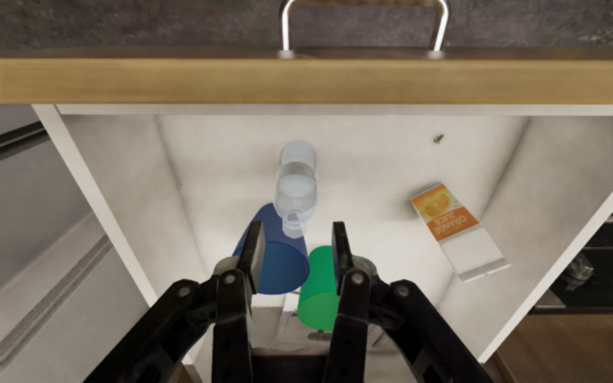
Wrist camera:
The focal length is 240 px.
Q: How far are the gripper fingertips from the small clear bottle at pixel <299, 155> (mm)? Number only.
A: 86
Q: how much to nudge the hand left or right for the spot at pixel <553, 247>
Use mm. Number only. Positive means right.
A: 227
Q: What advance is still needed to bring the fingertips level with the spot at pixel <47, 246> (mm)? Number only.
A: 68
Q: Do we move right or left to line up with the spot at pixel <47, 246>?
A: left
Q: Tell me the distance from the viewpoint to the spot at pixel <144, 187>. Use mm. Number only.
A: 221
Q: Gripper needs to go left or right to reach the spot at pixel <144, 187>?
A: left
